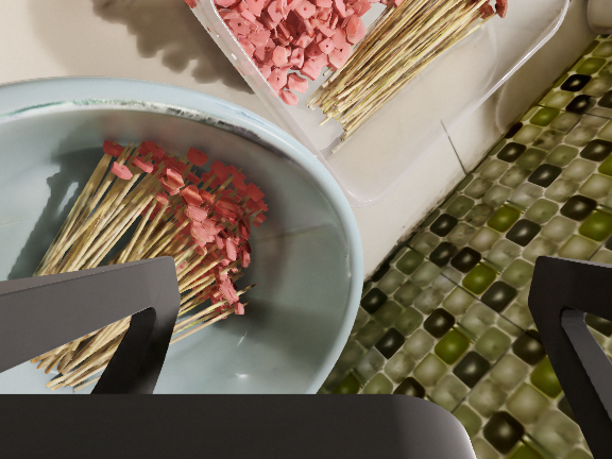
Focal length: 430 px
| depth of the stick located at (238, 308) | 40cm |
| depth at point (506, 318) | 40cm |
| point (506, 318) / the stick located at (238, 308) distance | 25cm |
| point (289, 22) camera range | 34cm |
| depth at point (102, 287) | 8cm |
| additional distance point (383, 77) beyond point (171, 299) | 30cm |
